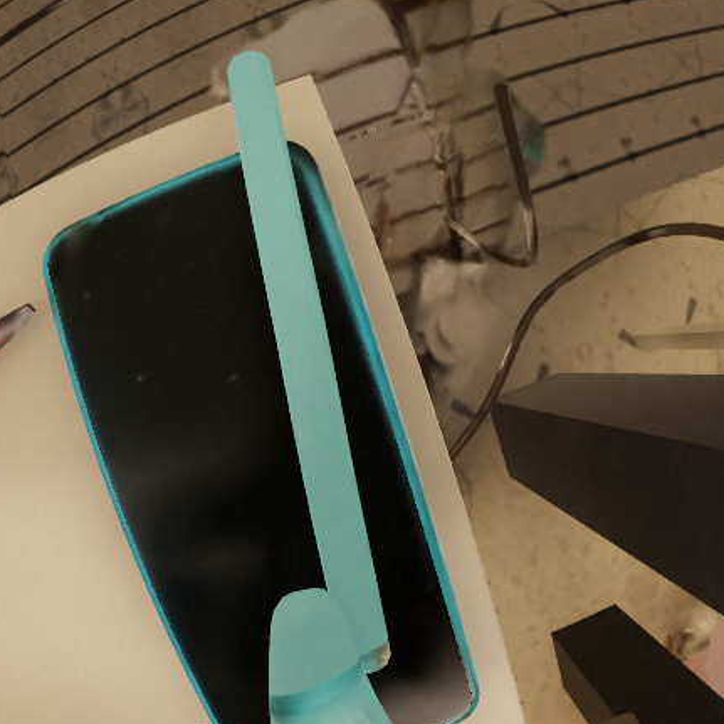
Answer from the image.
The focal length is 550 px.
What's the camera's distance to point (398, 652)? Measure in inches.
About 5.2 in.
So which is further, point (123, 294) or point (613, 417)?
Point (613, 417).
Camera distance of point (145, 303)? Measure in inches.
About 5.2 in.
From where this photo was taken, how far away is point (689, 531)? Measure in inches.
About 13.9 in.
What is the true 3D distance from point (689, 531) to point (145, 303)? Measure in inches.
About 15.9 in.
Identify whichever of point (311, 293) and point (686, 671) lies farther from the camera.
Point (686, 671).
